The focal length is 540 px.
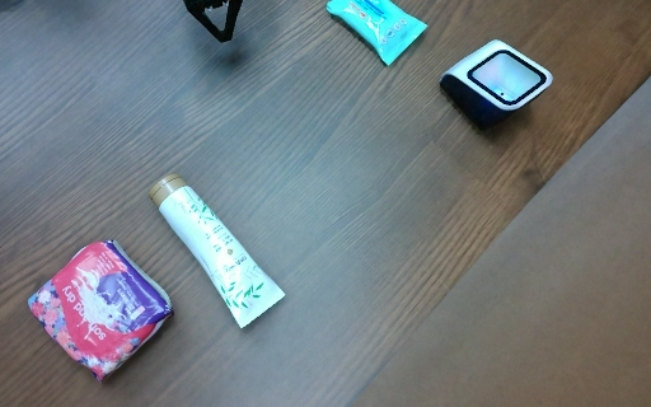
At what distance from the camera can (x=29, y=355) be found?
65.2 centimetres

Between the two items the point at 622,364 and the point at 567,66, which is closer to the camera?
the point at 622,364

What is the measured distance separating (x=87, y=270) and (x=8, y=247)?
5.30 inches

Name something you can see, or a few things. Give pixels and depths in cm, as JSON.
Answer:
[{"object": "light blue packet", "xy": [376, 20], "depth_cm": 77.1}, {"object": "barcode scanner", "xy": [514, 83], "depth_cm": 73.5}, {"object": "white container", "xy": [229, 253], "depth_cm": 66.0}]

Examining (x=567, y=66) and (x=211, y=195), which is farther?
(x=567, y=66)

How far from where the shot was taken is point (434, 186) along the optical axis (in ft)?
2.44

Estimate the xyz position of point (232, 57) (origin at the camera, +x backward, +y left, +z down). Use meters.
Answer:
(-0.774, 0.133, -0.207)

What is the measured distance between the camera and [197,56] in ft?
2.53

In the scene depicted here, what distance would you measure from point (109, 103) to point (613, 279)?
2.175 ft

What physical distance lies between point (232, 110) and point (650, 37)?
641mm

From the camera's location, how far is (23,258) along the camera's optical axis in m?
0.68

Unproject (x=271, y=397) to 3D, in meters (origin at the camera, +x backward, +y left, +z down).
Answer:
(-0.657, 0.065, 0.234)

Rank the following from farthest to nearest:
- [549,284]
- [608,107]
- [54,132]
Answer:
[608,107]
[54,132]
[549,284]

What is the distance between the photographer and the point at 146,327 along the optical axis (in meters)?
0.62

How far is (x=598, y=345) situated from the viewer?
0.24 metres

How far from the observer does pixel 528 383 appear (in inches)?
10.83

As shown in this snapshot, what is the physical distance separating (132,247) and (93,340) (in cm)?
12.8

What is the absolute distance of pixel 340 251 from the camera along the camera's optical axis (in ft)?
2.33
